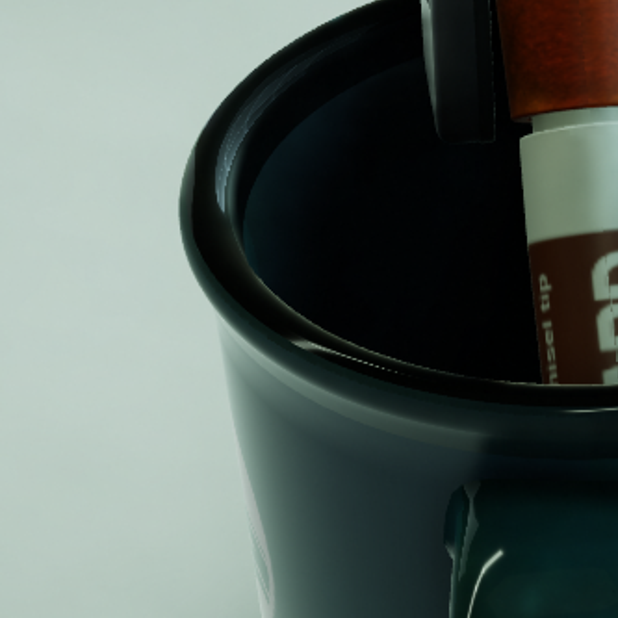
[request] Kindly provide the distance between pixel (x=574, y=240) and the marker near (x=581, y=221). Answer in a sentence.
[reply] They're about 0.3 centimetres apart.
[request] Can you estimate how far pixel (x=177, y=160) is from pixel (x=62, y=566)? Answer in a sentence.
[reply] It comes to 11.0 centimetres.
[request] depth of the marker near (x=581, y=221)
Tell me briefly.
[reply] 50.3 centimetres from the camera.
